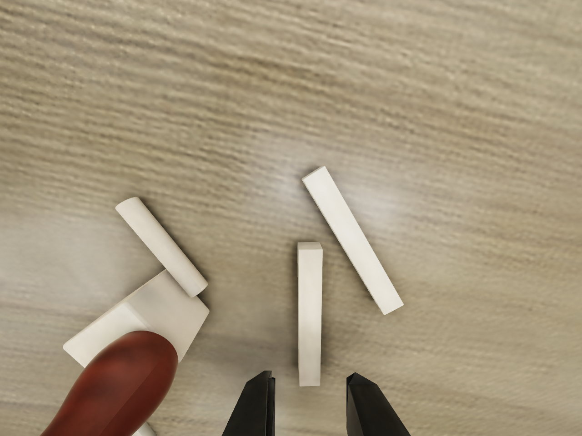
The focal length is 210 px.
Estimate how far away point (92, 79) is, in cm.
7.9
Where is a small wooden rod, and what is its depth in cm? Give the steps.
Location: (157, 241)
Edges: (124, 200), (201, 291)
Size in the image = √((201 − 124)² + (291 − 200)²) = 119 px
True size ≈ 4.8 cm
Distance = focal length × true size ÷ size in the image = 210 × 4.8 ÷ 119 = 8.5 cm
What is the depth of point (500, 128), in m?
0.085
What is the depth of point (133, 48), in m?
0.077
